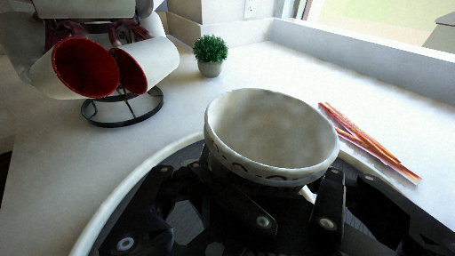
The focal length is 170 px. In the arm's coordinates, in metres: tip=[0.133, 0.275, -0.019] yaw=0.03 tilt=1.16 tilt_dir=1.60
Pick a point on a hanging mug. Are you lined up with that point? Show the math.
Hanging mug: pixel (159, 62)
Spot straight below the gripper: (245, 178)
Gap right in the image ≈ -0.151 m
Gap up in the image ≈ 0.214 m
Image right, in the arm's axes = (cos(yaw), sin(yaw)) = (cos(0.03), sin(0.03)) = (1.000, 0.030)
Image up, in the arm's axes = (-sin(yaw), cos(yaw)) = (-0.030, 1.000)
Move = gap right * image right + gap up * image up = -0.151 * (1.000, 0.030) + 0.214 * (-0.030, 1.000) = (-0.157, 0.209) m
New position = tip + move = (0.133, 0.275) + (-0.157, 0.209) = (-0.024, 0.484) m
Distance to move = sqrt((-0.157)^2 + 0.209^2) = 0.261 m
Lined up (within 0.02 m)? 0.261 >= 0.02, so no
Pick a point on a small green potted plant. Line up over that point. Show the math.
Small green potted plant: pixel (217, 54)
Spot straight below the gripper: (245, 178)
Gap right in the image ≈ -0.051 m
Gap up in the image ≈ 0.424 m
Image right, in the arm's axes = (cos(yaw), sin(yaw)) = (cos(0.03), sin(0.03)) = (1.000, 0.030)
Image up, in the arm's axes = (-sin(yaw), cos(yaw)) = (-0.030, 1.000)
Move = gap right * image right + gap up * image up = -0.051 * (1.000, 0.030) + 0.424 * (-0.030, 1.000) = (-0.064, 0.422) m
New position = tip + move = (0.133, 0.275) + (-0.064, 0.422) = (0.069, 0.697) m
Distance to move = sqrt((-0.064)^2 + 0.422^2) = 0.427 m
Lined up to begin with (within 0.02 m)? 0.427 >= 0.02, so no
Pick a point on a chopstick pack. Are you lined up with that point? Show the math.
Chopstick pack: pixel (326, 107)
Spot straight below the gripper: (245, 178)
Gap right in the image ≈ 0.255 m
Gap up in the image ≈ 0.282 m
Image right, in the arm's axes = (cos(yaw), sin(yaw)) = (cos(0.03), sin(0.03)) = (1.000, 0.030)
Image up, in the arm's axes = (-sin(yaw), cos(yaw)) = (-0.030, 1.000)
Move = gap right * image right + gap up * image up = 0.255 * (1.000, 0.030) + 0.282 * (-0.030, 1.000) = (0.247, 0.290) m
New position = tip + move = (0.133, 0.275) + (0.247, 0.290) = (0.380, 0.565) m
Distance to move = sqrt(0.247^2 + 0.290^2) = 0.381 m
Lined up (within 0.02 m)? 0.381 >= 0.02, so no
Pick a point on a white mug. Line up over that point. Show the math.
White mug: pixel (66, 60)
Spot straight below the gripper: (245, 178)
Gap right in the image ≈ -0.312 m
Gap up in the image ≈ 0.201 m
Image right, in the arm's axes = (cos(yaw), sin(yaw)) = (cos(0.03), sin(0.03)) = (1.000, 0.030)
Image up, in the arm's axes = (-sin(yaw), cos(yaw)) = (-0.030, 1.000)
Move = gap right * image right + gap up * image up = -0.312 * (1.000, 0.030) + 0.201 * (-0.030, 1.000) = (-0.318, 0.192) m
New position = tip + move = (0.133, 0.275) + (-0.318, 0.192) = (-0.185, 0.467) m
Distance to move = sqrt((-0.318)^2 + 0.192^2) = 0.371 m
Lined up to begin with (within 0.02 m)? 0.371 >= 0.02, so no
